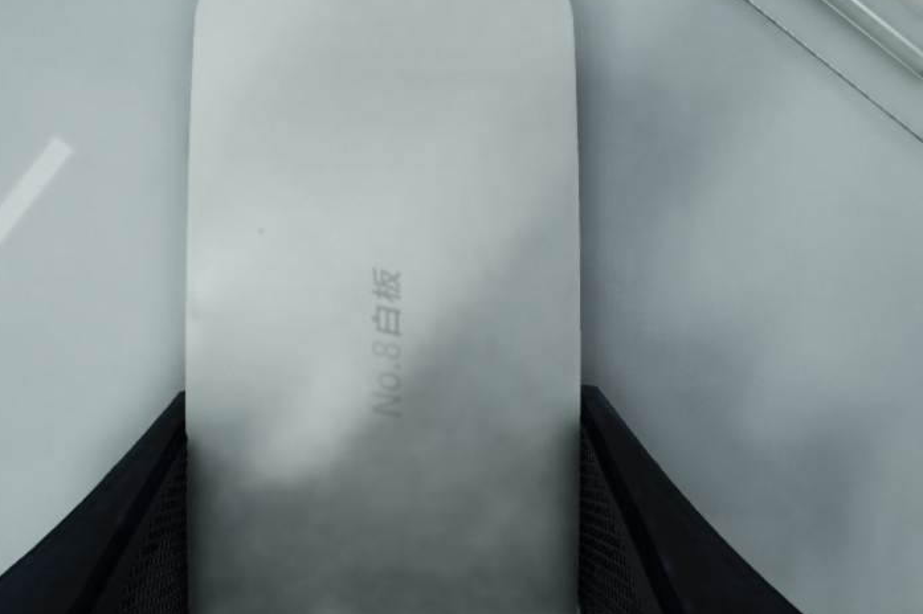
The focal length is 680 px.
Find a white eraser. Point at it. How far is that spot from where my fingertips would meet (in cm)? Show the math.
Where the fingertips would meet: pixel (389, 427), depth ≈ 11.8 cm
White eraser: pixel (429, 232), depth ≈ 10.0 cm
Forward = object depth − fingertip depth = 10.0 − 11.8 = -1.8 cm
Right of the fingertips ≈ 0.7 cm
Down from the fingertips ≈ -3.3 cm
Straight-line distance = √(forward² + right² + down²) = √((-1.8)² + 0.7² + (-3.3)²) = 3.8 cm
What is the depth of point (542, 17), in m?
0.11
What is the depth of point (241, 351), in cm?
10.0
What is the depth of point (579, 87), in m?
0.13
